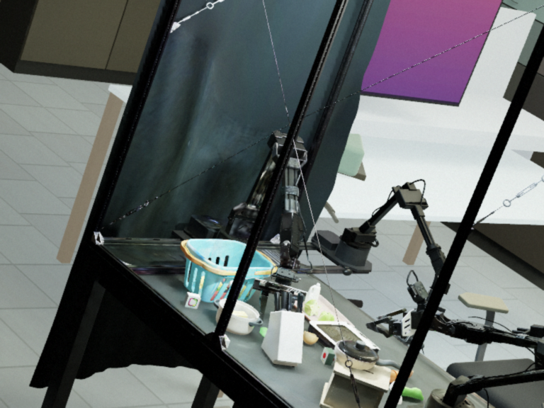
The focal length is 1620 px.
[request] Guess how far the knife block at (289, 339) is from the lens. (Unit: m)
[reply] 4.30m
[request] Guess how far the black toy pot lid at (352, 348) is from the lens. (Unit: m)
[reply] 4.18m
[request] Guess how far the teal basket at (222, 248) is from the lens. (Unit: m)
[reply] 4.68m
[request] Guess how far the surface at (192, 79) is from the lens. (Unit: m)
[reply] 4.63m
[request] Guess how far the surface at (489, 377) is from the lens. (Unit: m)
[reply] 4.16m
